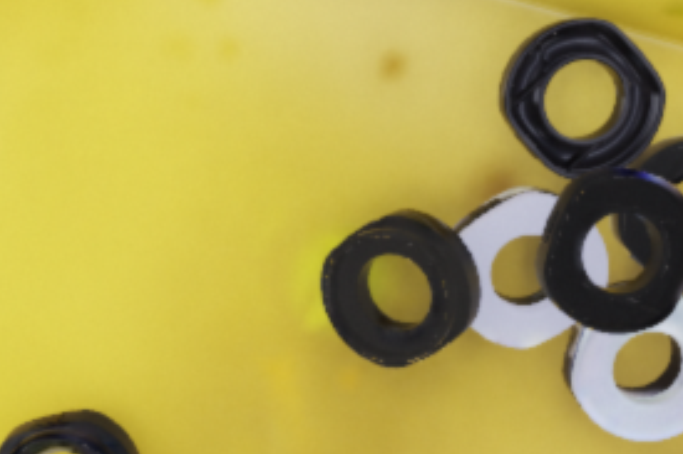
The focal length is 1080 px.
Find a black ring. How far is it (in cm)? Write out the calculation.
Location: (339, 301)
Opposite edges: (336, 332), (466, 245)
Size in pixels = sqrt((466 - 336)^2 + (332 - 245)^2) = 156 px
Real size ≈ 2.7 cm
Distance = focal length * real size / size in pixels = 1080 * 2.7 / 156 = 18.7 cm
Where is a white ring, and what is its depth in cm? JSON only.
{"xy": [532, 204], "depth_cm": 18.1}
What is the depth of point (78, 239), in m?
0.193
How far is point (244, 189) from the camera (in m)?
0.191
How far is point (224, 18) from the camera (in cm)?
18.5
